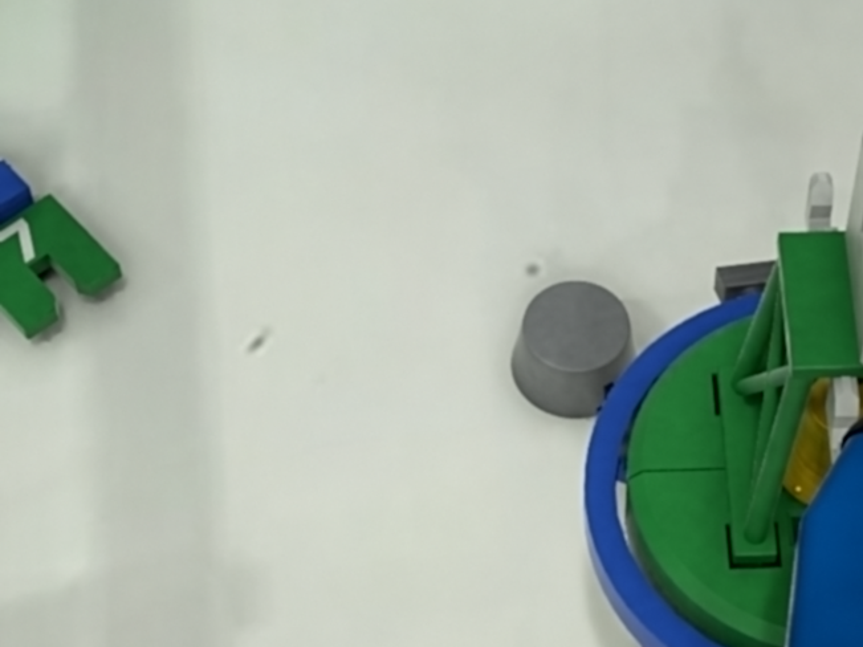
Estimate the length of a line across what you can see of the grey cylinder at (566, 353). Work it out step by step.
True span ≈ 3.8 cm
Edge pixels: (533, 404), (609, 290)
Span in the image = √((609 - 533)² + (404 - 290)²) = 137 px
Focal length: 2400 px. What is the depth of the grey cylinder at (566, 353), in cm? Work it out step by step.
Depth = focal length × true span / span in the image = 2400 × 3.8 / 137 = 66.6 cm
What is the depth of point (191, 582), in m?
0.630
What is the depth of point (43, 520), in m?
0.636
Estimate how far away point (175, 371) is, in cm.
66.0
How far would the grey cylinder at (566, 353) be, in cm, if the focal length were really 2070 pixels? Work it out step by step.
Depth = focal length × true span / span in the image = 2070 × 3.8 / 137 = 57.4 cm
